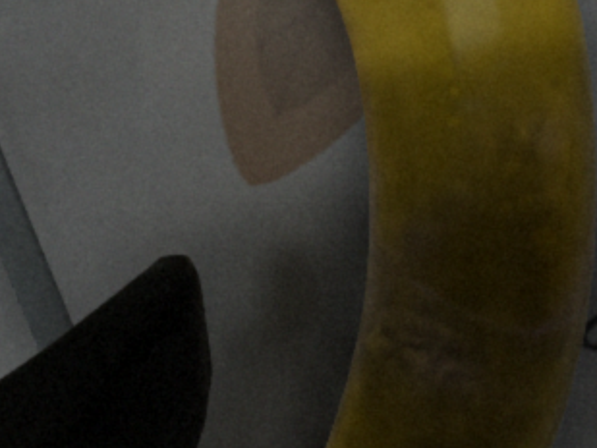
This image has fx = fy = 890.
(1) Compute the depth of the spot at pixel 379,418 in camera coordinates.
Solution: about 12.6 centimeters
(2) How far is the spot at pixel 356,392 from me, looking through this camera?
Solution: about 13.1 centimeters
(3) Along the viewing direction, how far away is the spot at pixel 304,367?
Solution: about 16.2 centimeters
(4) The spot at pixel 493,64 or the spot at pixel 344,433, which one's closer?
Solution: the spot at pixel 493,64
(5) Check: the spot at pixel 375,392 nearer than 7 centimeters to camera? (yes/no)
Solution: no
